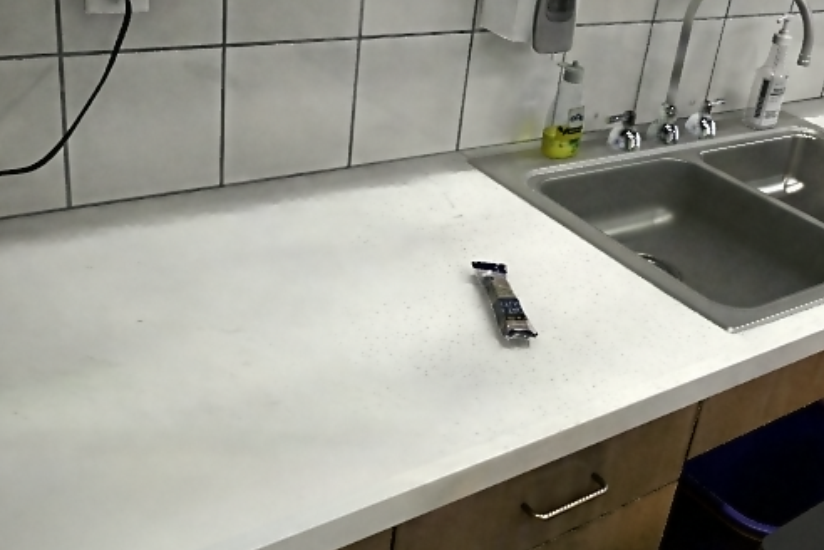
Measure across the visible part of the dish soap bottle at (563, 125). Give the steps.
Real size ≈ 12.6 cm
Edge pixels: (557, 159), (572, 84)
Size in pixels = sqrt((572 - 557)^2 + (159 - 84)^2) = 76 px
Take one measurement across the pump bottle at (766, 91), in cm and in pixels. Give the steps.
Real size ≈ 16.5 cm
Edge pixels: (756, 128), (780, 45)
Size in pixels = sqrt((780 - 756)^2 + (128 - 45)^2) = 86 px
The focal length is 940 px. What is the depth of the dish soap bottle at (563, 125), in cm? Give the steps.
Distance = focal length * real size / size in pixels = 940 * 12.6 / 76 = 155.8 cm
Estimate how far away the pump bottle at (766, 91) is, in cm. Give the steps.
Distance = focal length * real size / size in pixels = 940 * 16.5 / 86 = 180.3 cm
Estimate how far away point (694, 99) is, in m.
1.86
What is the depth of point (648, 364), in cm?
105.0
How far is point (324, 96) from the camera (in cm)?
134.6
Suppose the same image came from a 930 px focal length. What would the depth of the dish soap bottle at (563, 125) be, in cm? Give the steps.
Distance = focal length * real size / size in pixels = 930 * 12.6 / 76 = 154.2 cm
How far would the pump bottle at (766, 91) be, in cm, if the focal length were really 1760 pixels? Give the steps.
Distance = focal length * real size / size in pixels = 1760 * 16.5 / 86 = 337.7 cm
